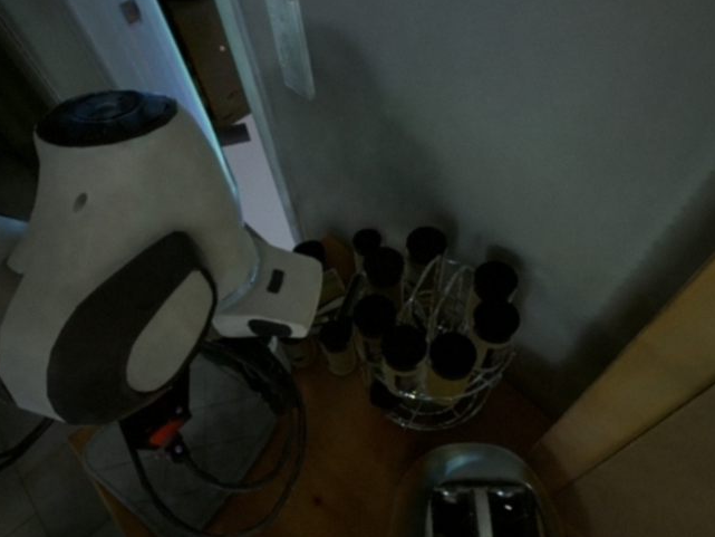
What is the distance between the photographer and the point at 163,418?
31.7 centimetres

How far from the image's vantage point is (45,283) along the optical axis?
0.21 m

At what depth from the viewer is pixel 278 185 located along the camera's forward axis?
2.765 ft

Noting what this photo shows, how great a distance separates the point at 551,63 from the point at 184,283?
29.0 cm

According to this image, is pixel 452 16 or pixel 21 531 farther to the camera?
pixel 21 531

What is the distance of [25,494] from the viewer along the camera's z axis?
4.760ft

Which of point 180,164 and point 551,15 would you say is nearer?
point 180,164

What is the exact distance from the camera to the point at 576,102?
33.4 centimetres

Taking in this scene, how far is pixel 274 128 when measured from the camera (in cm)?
72.7

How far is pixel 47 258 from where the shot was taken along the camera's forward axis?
0.700 ft

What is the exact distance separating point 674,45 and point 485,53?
0.14m

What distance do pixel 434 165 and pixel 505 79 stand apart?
146 millimetres

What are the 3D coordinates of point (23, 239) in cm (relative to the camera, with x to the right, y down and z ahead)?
(-15.7, -1.3, 21.9)

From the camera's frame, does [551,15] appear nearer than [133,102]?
No

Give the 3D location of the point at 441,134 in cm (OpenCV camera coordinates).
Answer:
(8.5, -13.4, 46.5)

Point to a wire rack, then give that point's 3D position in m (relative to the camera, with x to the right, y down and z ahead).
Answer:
(409, 404), at (0.073, 0.188, 0.626)

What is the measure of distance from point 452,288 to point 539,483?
295mm

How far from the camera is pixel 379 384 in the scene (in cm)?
56.4
